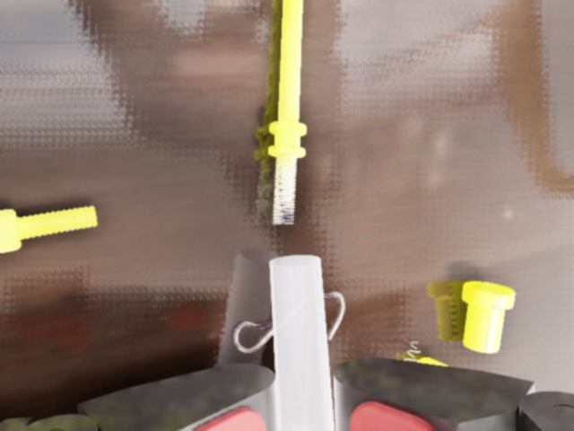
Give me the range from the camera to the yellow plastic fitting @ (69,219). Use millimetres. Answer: 159 millimetres
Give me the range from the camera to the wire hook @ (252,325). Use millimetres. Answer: 192 millimetres
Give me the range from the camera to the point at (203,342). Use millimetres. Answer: 186 millimetres
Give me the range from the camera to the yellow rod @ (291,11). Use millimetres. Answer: 193 millimetres
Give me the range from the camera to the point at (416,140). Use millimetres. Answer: 231 millimetres
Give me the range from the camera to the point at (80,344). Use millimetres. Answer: 167 millimetres
